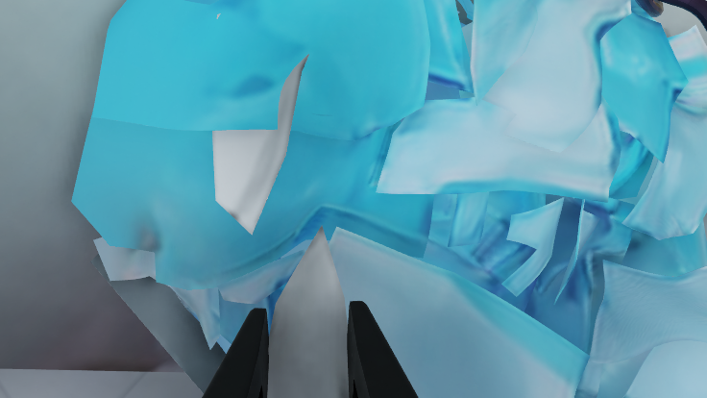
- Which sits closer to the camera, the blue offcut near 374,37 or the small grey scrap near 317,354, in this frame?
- The small grey scrap is the nearer one.
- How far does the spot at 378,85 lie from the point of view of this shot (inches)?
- The camera is 5.8in from the spot at 378,85.
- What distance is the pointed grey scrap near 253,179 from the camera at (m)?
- Approximately 0.136m.
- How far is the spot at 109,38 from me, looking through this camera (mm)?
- Its depth is about 164mm.
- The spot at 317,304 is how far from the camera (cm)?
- Around 11.3cm.
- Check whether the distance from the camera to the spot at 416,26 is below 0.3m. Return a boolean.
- True
